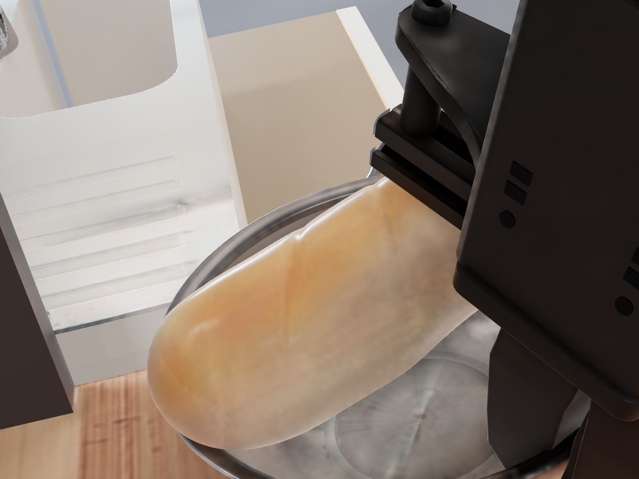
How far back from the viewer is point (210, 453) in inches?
6.94

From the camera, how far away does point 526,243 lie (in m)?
0.11

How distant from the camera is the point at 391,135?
0.537 ft

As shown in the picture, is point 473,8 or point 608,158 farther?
point 473,8

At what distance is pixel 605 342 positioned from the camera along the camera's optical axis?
10.8cm

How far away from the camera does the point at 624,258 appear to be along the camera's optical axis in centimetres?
10.0

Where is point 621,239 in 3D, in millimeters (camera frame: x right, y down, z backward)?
(29, 0, -99)

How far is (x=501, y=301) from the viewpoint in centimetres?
11.7

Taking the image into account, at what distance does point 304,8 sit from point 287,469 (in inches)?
72.28

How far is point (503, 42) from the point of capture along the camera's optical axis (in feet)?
0.49

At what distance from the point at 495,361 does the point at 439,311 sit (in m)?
0.02

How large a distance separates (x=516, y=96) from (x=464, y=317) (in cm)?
9.5

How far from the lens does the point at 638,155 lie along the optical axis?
0.09 metres

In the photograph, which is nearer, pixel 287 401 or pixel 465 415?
pixel 287 401

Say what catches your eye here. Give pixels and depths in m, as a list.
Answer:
- bun (249, 341): 0.166 m

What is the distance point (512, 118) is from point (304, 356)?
0.07 m

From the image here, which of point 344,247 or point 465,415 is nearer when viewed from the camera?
point 344,247

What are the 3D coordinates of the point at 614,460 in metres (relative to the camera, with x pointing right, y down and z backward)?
(0.042, 0.032, -0.148)
